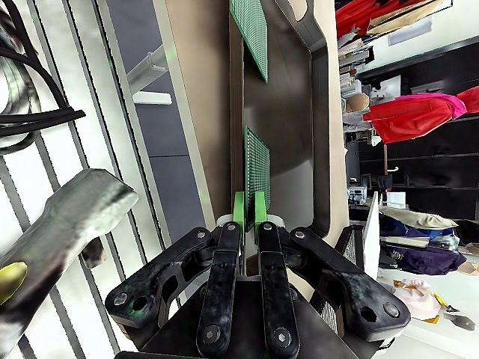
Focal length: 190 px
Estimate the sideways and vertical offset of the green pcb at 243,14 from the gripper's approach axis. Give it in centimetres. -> In the gripper frame, pointing the fingers straight at the green pcb at 243,14 calls for a shift of 1.0 cm left and 14.0 cm up.
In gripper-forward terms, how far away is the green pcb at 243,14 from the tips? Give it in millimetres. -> 89 mm from the fingertips.
